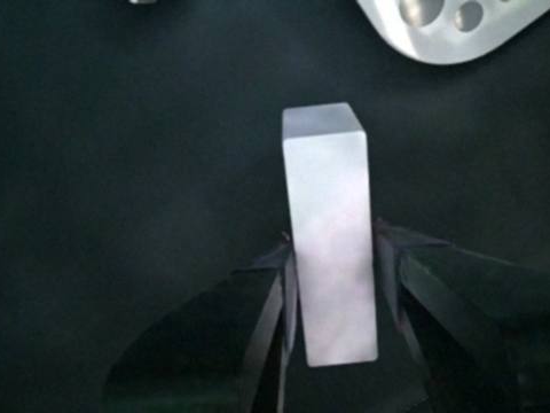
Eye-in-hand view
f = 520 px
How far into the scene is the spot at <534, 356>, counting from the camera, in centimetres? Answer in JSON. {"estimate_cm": 7.1}
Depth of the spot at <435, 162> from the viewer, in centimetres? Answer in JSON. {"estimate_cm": 20.5}
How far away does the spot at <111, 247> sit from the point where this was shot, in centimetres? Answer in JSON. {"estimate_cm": 21.8}
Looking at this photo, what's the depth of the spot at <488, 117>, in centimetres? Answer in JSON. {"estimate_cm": 19.8}
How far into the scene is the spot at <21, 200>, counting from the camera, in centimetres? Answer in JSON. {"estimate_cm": 21.1}
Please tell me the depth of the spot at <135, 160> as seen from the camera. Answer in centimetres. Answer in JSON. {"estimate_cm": 20.5}
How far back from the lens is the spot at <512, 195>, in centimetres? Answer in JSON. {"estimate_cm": 21.0}
